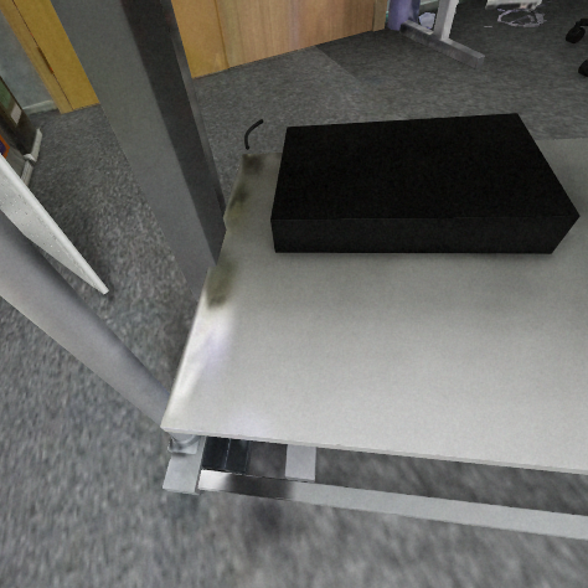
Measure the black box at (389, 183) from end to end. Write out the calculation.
Real span: about 36.4 cm
Endpoints: (276, 183), (560, 183)
Apparent span = 560 - 276 = 284 px
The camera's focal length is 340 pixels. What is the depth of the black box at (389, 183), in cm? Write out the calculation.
Distance from the camera = focal length * real span / apparent span = 340 * 36.4 / 284 = 43.6 cm
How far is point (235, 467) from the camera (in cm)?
59.3
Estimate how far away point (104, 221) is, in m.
1.175
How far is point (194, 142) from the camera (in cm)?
41.8
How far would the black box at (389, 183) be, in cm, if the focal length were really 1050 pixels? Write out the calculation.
Distance from the camera = focal length * real span / apparent span = 1050 * 36.4 / 284 = 134.6 cm
